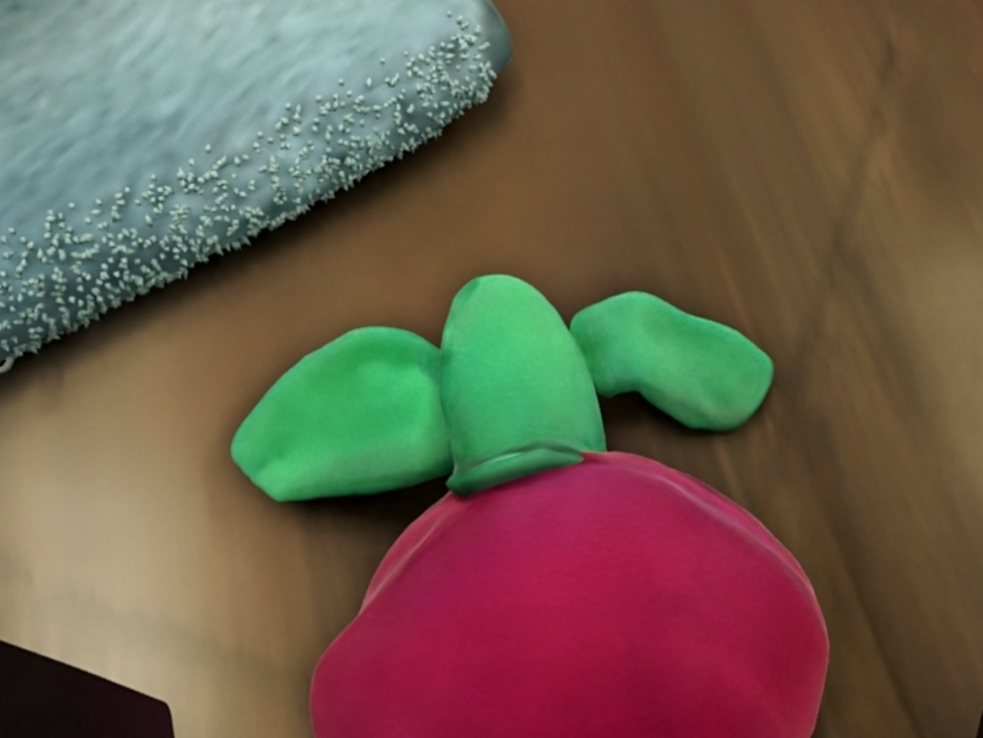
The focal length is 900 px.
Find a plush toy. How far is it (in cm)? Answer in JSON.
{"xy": [623, 647], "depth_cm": 9.2}
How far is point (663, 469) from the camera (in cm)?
12.0
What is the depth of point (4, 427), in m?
0.143
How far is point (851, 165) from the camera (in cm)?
17.6
